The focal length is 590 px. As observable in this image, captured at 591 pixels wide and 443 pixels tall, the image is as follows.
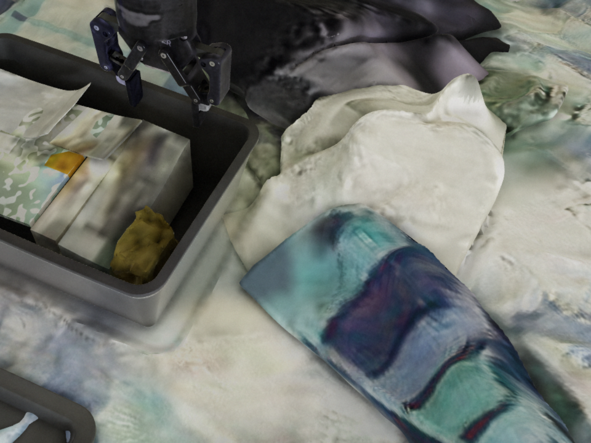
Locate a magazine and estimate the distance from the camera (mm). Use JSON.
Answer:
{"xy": [1, 179], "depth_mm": 610}

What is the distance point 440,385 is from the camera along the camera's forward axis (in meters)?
0.51

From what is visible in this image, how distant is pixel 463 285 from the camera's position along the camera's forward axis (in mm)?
599

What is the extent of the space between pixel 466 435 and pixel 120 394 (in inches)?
12.16

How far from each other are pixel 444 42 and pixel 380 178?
0.26 m

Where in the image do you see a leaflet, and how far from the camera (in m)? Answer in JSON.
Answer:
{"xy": [99, 149], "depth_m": 0.622}

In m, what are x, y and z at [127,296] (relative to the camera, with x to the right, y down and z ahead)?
(-0.154, 0.068, 0.527)

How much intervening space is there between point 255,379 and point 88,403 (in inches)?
6.28

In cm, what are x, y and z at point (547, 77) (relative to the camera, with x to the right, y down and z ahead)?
(35.5, -20.4, 85.2)

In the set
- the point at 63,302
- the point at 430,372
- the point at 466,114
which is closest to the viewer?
the point at 430,372

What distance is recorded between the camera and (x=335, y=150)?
0.68m

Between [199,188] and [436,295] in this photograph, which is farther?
[199,188]

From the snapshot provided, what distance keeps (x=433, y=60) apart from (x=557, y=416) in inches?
19.24

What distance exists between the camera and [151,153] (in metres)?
0.64

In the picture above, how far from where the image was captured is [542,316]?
60.9cm

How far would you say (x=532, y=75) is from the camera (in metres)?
0.83

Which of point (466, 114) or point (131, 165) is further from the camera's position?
point (466, 114)

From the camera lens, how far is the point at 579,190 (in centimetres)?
71.5

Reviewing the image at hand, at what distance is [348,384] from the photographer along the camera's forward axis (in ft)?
1.91
